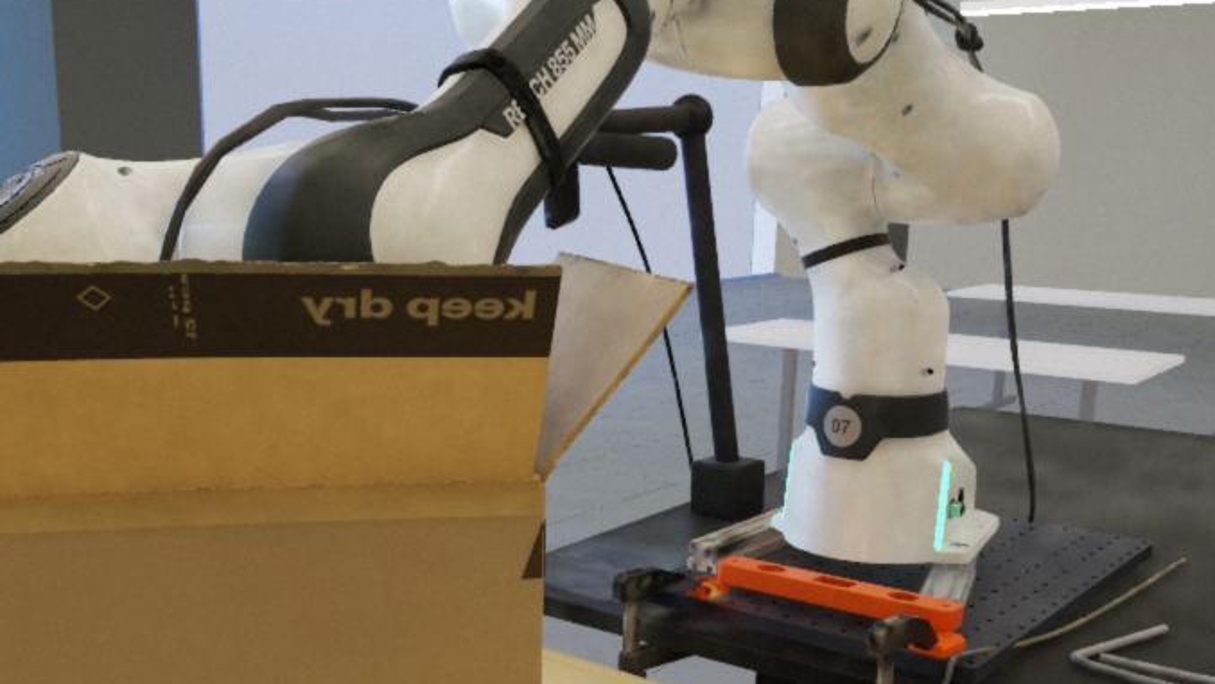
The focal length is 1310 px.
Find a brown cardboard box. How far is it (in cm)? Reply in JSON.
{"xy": [148, 650], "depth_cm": 50.3}
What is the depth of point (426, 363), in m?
0.468
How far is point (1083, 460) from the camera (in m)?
1.710
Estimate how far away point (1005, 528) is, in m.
1.324
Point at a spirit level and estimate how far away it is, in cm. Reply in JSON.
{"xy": [767, 577], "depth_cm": 107.0}
